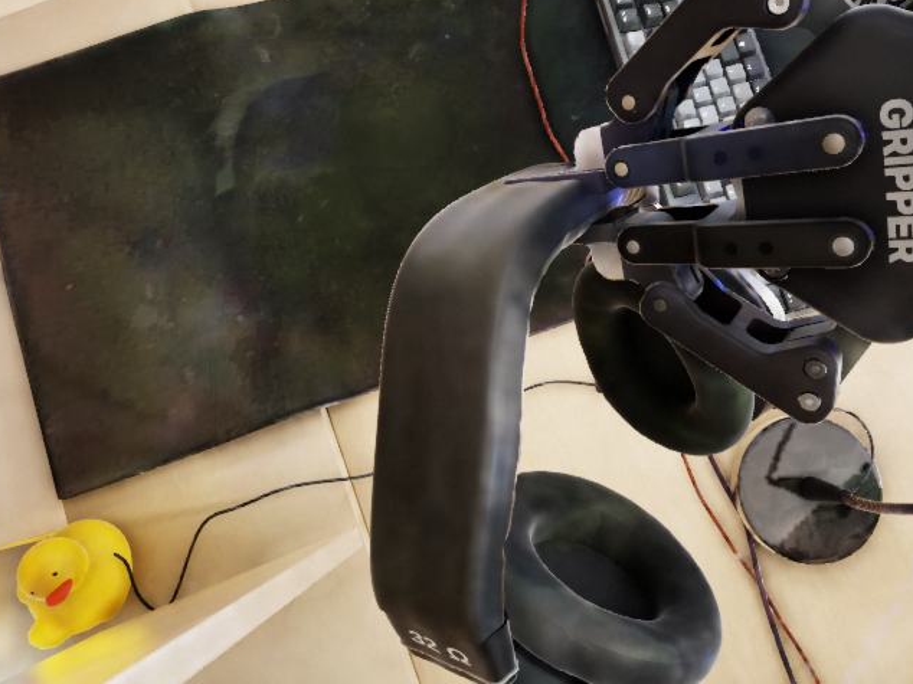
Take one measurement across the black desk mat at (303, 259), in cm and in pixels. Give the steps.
True size ≈ 40.1 cm
Edges: (233, 7), (343, 401)
Size in pixels = √((343 − 233)² + (401 − 7)²) = 409 px
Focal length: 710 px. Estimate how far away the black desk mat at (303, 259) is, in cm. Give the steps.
Distance = focal length × true size ÷ size in pixels = 710 × 40.1 ÷ 409 = 69.6 cm
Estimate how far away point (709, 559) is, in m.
0.599
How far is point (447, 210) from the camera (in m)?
0.214
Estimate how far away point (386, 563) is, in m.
0.190
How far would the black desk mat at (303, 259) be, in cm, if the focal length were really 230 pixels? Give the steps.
Distance = focal length × true size ÷ size in pixels = 230 × 40.1 ÷ 409 = 22.6 cm
